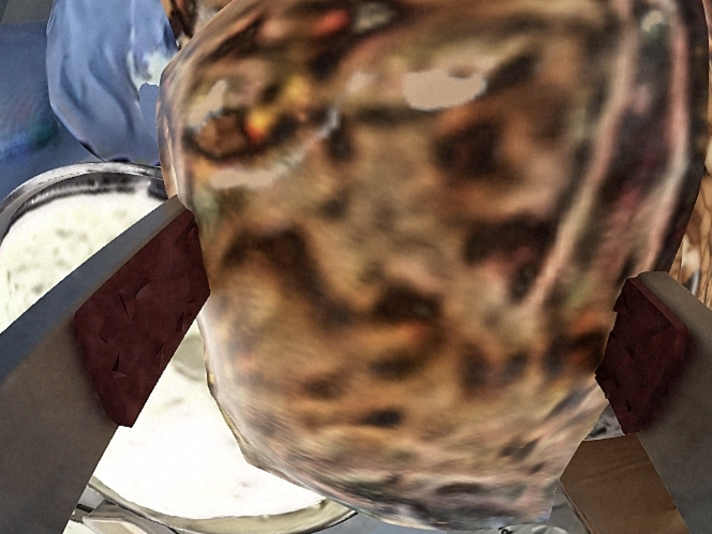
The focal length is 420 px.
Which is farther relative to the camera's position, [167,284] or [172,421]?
[172,421]

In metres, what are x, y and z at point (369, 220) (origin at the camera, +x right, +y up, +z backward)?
(0.002, 0.006, -0.051)

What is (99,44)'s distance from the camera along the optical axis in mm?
197

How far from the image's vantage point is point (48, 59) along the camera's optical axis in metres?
0.184

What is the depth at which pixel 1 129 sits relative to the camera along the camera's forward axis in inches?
6.27

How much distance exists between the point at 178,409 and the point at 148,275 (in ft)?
0.595

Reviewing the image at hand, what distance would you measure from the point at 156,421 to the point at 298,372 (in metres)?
0.188

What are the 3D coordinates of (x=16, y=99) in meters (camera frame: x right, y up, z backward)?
(-0.188, 0.090, -0.165)

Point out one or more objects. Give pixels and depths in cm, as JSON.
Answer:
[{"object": "filled snack bag", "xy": [544, 102], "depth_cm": 4.2}]

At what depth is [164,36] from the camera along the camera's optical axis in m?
0.207

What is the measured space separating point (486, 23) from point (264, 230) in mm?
38

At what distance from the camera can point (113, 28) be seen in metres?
0.199

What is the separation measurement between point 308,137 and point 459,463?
57 millimetres

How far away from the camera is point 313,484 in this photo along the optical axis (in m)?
0.086

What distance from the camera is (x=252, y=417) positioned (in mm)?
89

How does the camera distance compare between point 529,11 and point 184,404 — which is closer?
point 529,11

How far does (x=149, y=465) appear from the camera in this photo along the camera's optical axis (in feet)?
0.739

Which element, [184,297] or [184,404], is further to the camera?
[184,404]
